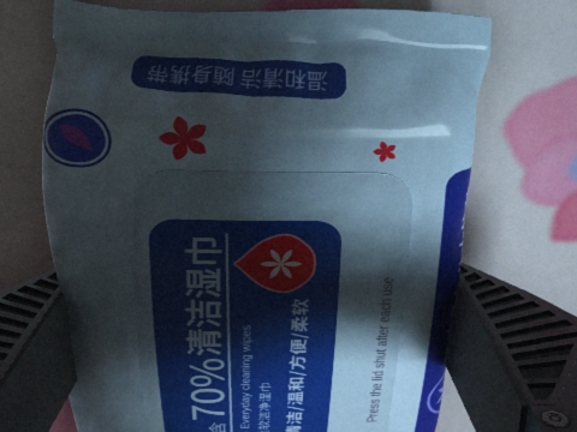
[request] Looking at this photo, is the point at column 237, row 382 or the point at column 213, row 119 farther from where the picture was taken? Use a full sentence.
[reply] In terms of distance to the camera, between the point at column 237, row 382 and the point at column 213, row 119 the larger belongs to the point at column 237, row 382.
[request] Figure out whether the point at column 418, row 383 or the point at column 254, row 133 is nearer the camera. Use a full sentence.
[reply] Between the point at column 254, row 133 and the point at column 418, row 383, the one that comes first in depth is the point at column 254, row 133.
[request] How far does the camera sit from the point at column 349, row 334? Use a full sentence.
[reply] The depth of the point at column 349, row 334 is 178 mm.
